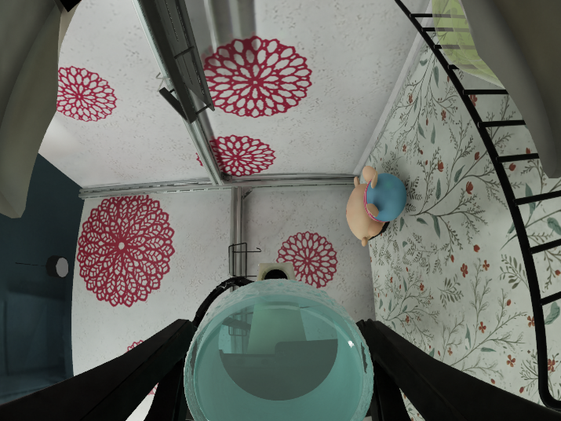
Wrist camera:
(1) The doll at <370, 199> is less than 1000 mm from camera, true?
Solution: yes
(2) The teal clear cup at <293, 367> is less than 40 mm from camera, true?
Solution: no
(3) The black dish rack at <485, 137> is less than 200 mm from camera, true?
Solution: yes
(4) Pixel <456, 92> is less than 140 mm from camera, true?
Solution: no
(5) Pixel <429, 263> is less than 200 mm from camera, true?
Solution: no
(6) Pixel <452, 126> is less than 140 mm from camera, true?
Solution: no
